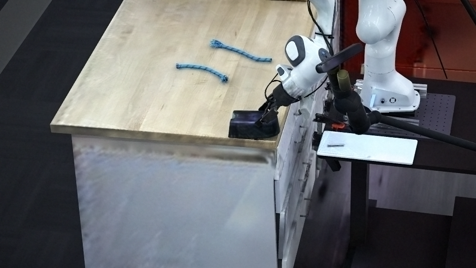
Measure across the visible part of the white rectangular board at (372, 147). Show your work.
Real size ≈ 34.0 cm
Edge pixels: (319, 142), (415, 152)
Apparent size = √((415 − 319)² + (152 − 142)²) = 97 px
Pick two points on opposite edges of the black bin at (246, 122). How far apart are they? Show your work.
Real size ≈ 17.0 cm
Edge pixels: (229, 124), (279, 125)
Apparent size = √((279 − 229)² + (125 − 124)²) = 50 px
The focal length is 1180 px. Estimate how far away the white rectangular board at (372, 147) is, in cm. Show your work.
Depth = focal length × real size / apparent size = 1180 × 34.0 / 97 = 413.6 cm
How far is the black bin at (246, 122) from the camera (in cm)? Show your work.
Depth = focal length × real size / apparent size = 1180 × 17.0 / 50 = 401.2 cm
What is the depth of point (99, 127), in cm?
416.4
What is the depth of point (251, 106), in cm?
422.8
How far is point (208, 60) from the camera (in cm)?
451.3
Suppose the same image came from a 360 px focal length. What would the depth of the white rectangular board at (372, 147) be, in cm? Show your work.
Depth = focal length × real size / apparent size = 360 × 34.0 / 97 = 126.2 cm
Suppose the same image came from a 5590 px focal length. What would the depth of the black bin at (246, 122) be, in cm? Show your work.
Depth = focal length × real size / apparent size = 5590 × 17.0 / 50 = 1900.6 cm
